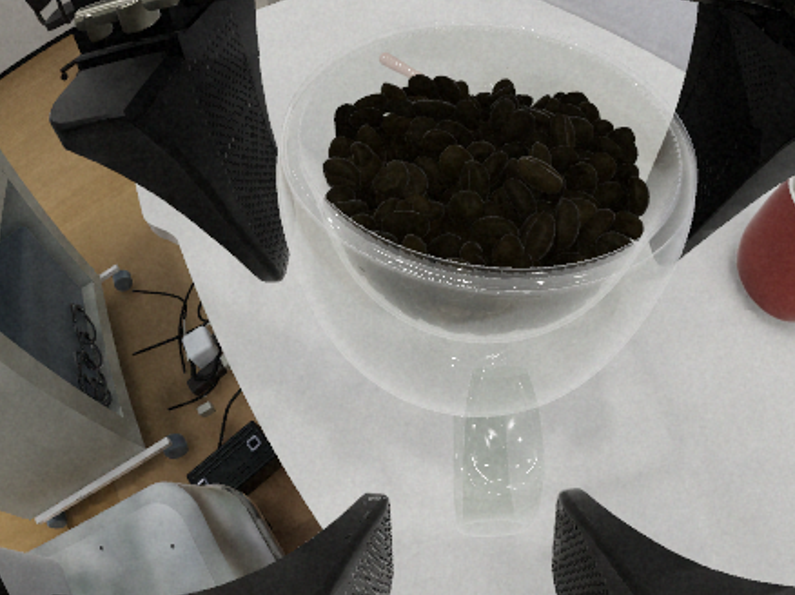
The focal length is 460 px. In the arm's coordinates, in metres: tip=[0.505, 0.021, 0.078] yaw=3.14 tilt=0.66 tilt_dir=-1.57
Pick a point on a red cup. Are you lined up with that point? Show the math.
Red cup: at (781, 278)
Going straight down, the gripper lands at: (463, 537)
Error right in the picture ≈ 0.215 m
Error up in the picture ≈ 0.130 m
Picture right, in the arm's axes = (cos(yaw), sin(yaw)) = (cos(3.14), sin(3.14)) = (-1.000, 0.002)
Picture up, in the arm's axes = (-sin(yaw), cos(yaw)) = (-0.002, -1.000)
Move = error right * picture right + error up * picture up = 0.215 * (-1.000, 0.002) + 0.130 * (-0.002, -1.000) = (-0.215, -0.130) m
New position = tip + move = (0.505, 0.021) + (-0.215, -0.130) = (0.290, -0.109) m
Length of the move = sqrt((-0.215)^2 + (-0.130)^2) = 0.251 m
Lined up (within 0.02 m)? 0.251 >= 0.02, so no
